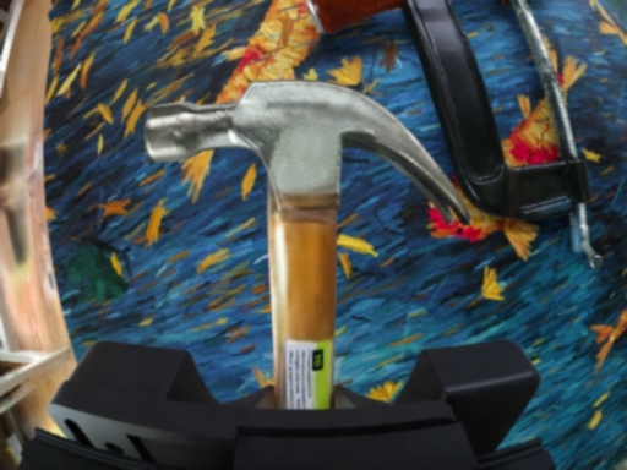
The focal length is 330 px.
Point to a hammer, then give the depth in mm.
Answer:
[301, 206], 120 mm

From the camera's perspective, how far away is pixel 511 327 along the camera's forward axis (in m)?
0.235

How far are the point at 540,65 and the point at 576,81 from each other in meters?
0.071

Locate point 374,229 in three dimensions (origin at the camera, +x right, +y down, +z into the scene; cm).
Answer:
(4.4, -0.4, 23.2)

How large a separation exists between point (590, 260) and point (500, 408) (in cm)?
19.8

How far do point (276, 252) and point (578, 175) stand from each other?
257 mm

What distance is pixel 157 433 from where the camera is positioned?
1.28 inches

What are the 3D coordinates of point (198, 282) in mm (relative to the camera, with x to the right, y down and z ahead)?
(-85, 35, 230)

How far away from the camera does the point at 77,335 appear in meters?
0.228

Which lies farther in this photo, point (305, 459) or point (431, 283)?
point (431, 283)

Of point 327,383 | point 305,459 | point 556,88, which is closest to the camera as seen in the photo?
point 305,459

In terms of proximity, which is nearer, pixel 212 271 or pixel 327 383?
pixel 327 383

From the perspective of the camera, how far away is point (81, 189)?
0.743 ft

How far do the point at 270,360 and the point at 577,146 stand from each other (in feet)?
1.114

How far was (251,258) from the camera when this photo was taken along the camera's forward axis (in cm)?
23.0

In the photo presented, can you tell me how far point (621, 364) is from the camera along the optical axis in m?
0.241

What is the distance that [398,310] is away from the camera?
9.19 inches

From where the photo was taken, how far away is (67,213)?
227 millimetres
